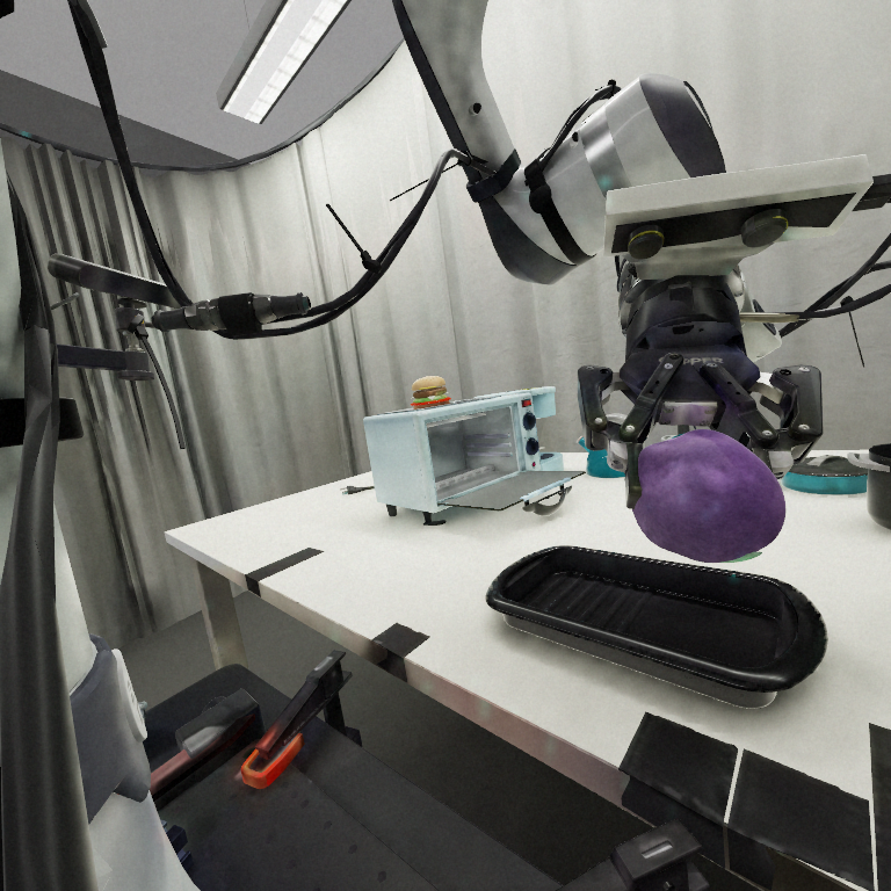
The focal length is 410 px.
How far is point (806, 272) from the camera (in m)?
0.979
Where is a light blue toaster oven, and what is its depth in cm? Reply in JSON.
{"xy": [417, 464], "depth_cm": 69.8}
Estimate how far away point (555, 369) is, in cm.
141.6
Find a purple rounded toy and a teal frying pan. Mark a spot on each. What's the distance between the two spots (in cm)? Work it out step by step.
Purple rounded toy: at (702, 480), depth ~ 19.7 cm
Teal frying pan: at (855, 483), depth ~ 57.2 cm
Gap in the image plane ~ 45.4 cm
Depth gap = 57.2 - 19.7 = 37.5 cm
Straight-line distance = sqrt(gap in the image plane**2 + depth gap**2) = sqrt(45.4**2 + 37.5**2) = 58.9 cm
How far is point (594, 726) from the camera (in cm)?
26.2
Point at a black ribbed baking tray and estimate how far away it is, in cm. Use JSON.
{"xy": [558, 592], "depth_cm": 43.0}
